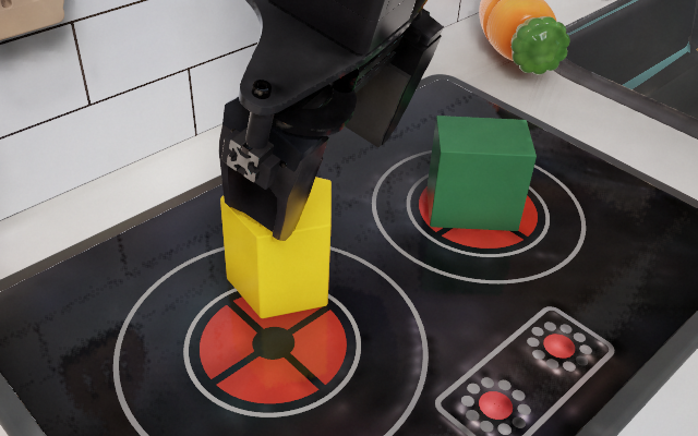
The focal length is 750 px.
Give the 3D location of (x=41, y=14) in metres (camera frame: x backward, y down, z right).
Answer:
(-0.256, -0.069, -0.105)

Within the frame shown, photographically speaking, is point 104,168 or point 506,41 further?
point 506,41

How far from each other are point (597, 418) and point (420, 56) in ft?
0.430

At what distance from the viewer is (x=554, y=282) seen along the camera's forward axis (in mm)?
288

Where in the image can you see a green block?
(465, 148)

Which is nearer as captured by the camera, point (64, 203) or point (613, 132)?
point (64, 203)

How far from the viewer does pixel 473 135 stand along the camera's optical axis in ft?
0.968

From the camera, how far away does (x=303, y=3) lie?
206 mm

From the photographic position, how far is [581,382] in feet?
0.828

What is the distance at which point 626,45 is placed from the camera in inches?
20.03

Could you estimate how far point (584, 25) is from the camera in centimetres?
46.6

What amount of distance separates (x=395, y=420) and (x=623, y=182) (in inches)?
6.69

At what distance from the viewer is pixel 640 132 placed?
14.96 inches

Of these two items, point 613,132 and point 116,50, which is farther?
point 613,132

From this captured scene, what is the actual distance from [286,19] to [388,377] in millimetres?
121

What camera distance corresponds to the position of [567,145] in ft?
1.185

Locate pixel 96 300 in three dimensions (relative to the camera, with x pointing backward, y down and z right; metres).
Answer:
(-0.272, 0.030, -0.092)

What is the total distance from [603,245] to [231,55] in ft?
0.618
